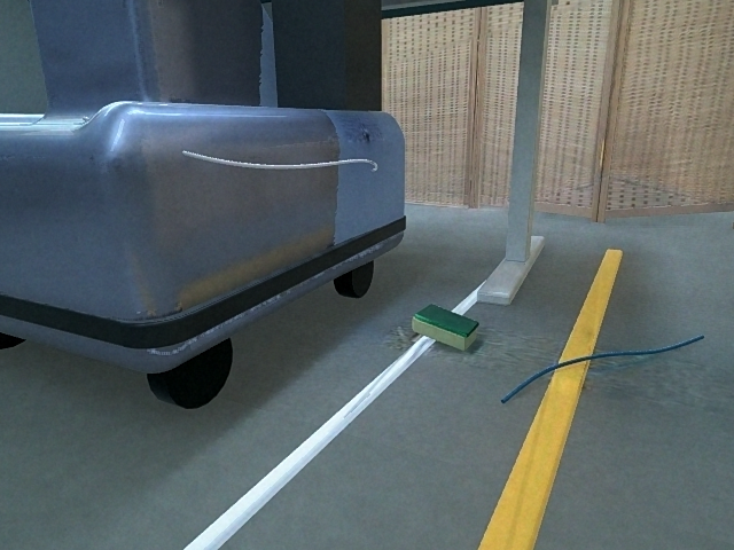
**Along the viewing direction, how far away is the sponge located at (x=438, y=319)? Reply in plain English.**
The z-distance from the camera to the sponge located at (x=438, y=319) is 2.8 ft.

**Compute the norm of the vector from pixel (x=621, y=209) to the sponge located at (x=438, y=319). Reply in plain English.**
The segment joining pixel (x=621, y=209) and the sponge located at (x=438, y=319) has a length of 4.3 ft.

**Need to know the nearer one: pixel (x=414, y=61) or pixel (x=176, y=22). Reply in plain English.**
Looking at pixel (x=414, y=61) and pixel (x=176, y=22), the camera sits closer to pixel (x=176, y=22).

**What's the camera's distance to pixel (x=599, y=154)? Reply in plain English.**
Pixel (x=599, y=154) appears at a camera distance of 6.0 ft.

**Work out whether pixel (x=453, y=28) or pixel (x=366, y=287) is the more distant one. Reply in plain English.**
Between pixel (x=453, y=28) and pixel (x=366, y=287), the greater distance from the camera belongs to pixel (x=453, y=28).

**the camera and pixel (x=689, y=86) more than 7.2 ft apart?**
Nope

